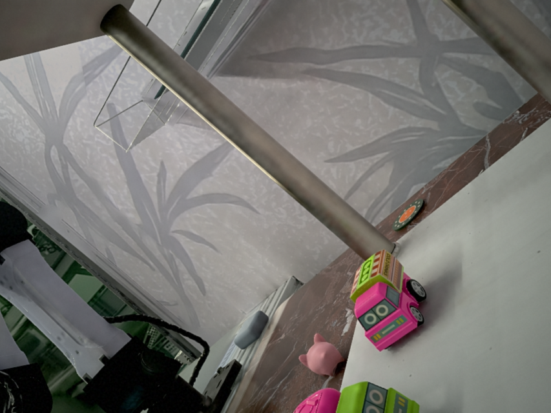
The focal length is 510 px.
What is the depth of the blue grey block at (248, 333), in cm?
79.5
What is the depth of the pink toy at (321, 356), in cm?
51.0
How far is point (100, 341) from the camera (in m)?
0.64
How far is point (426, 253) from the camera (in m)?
0.33
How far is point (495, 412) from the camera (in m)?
0.18
